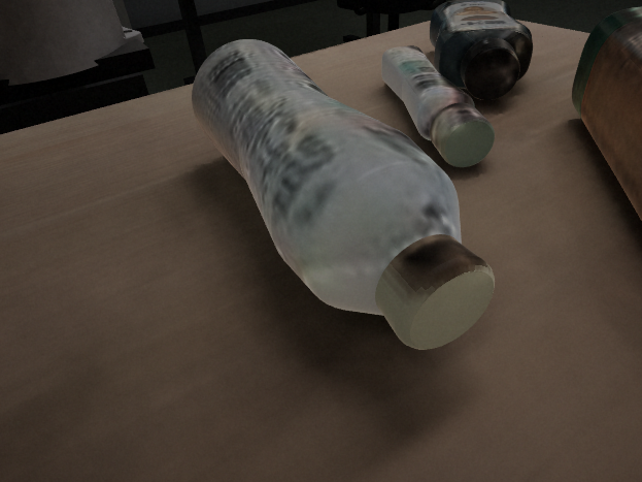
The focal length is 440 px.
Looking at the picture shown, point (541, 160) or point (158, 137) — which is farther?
point (158, 137)

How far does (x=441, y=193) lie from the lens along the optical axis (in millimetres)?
130

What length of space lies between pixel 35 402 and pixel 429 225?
13.8cm

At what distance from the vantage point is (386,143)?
0.439 feet

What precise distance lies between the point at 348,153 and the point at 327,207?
19 mm

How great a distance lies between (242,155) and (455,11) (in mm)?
264

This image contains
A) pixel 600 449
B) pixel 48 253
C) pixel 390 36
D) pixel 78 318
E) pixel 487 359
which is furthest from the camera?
pixel 390 36

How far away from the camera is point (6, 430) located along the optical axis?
13.6 cm

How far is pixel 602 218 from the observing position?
0.195 m

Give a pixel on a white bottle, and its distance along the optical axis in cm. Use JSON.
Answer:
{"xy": [360, 172], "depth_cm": 12.5}

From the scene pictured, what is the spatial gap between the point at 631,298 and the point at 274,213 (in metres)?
0.132

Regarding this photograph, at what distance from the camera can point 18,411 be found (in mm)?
141

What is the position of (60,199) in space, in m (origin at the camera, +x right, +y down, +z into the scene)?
(-0.145, -0.023, 0.243)

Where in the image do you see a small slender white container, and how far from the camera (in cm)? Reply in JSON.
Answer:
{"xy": [432, 94], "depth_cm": 24.8}

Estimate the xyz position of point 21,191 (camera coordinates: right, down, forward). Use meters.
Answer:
(-0.174, -0.029, 0.253)

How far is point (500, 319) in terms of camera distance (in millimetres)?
156

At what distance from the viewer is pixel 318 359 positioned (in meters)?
0.148

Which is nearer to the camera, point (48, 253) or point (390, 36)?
point (48, 253)

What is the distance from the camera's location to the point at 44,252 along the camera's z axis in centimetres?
20.6
